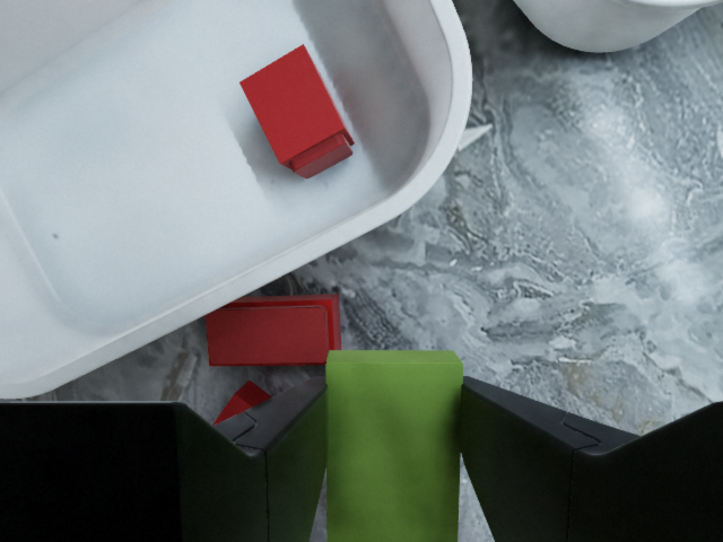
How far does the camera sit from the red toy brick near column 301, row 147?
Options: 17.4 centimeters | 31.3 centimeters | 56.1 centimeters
17.4 centimeters
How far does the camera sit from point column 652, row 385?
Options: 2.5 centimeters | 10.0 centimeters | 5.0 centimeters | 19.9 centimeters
19.9 centimeters
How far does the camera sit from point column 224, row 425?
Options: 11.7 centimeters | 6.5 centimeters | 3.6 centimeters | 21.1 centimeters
6.5 centimeters
